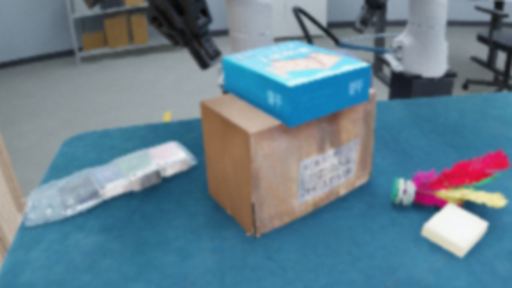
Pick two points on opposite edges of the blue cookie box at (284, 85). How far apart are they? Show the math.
Physical span ≈ 18.9 cm
Edge pixels: (236, 96), (370, 66)
Apparent span = sqrt((370 - 236)^2 + (96 - 66)^2) = 137 px
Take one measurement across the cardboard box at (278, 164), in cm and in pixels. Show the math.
Physical span ≈ 26.1 cm
Edge pixels: (206, 167), (372, 161)
Apparent span = sqrt((372 - 206)^2 + (167 - 161)^2) = 166 px
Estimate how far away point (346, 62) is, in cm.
53.8
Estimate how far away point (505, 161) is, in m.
0.515
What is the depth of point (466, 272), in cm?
46.4
